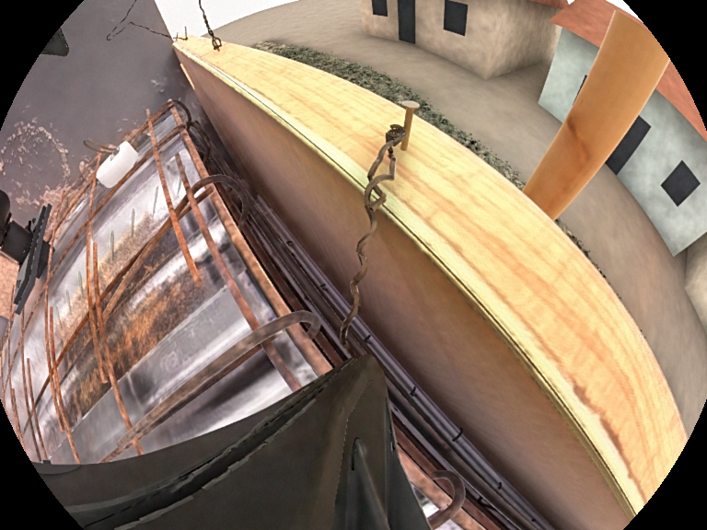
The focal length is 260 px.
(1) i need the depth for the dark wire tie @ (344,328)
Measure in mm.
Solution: About 70 mm
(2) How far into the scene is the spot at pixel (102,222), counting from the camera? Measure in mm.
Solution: About 231 mm
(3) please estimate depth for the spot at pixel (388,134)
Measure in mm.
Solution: About 83 mm
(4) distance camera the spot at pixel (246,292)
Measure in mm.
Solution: About 170 mm
